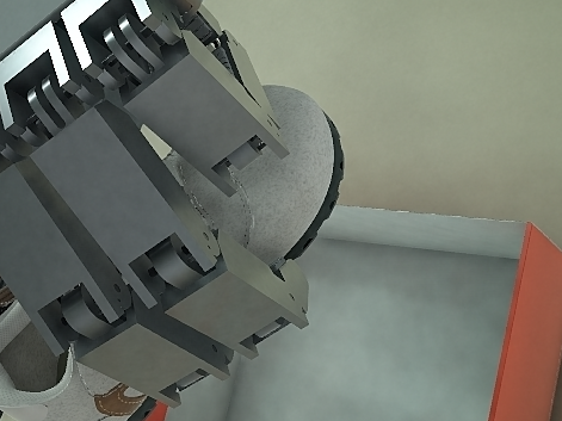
Query: Estimate depth: the spot at pixel (x=14, y=327). No need to be exact.
Result: 36 cm
Query: I need to know: is the spot at pixel (x=103, y=206) nearer the camera than the spot at pixel (x=307, y=47) is? (Y/N)
Result: Y
Query: Let me know the depth of the spot at pixel (x=205, y=59). No need to be exact.
Result: 26 cm
Query: Under 10 cm from the camera, the spot at pixel (x=81, y=156)? (Y/N)
Result: N
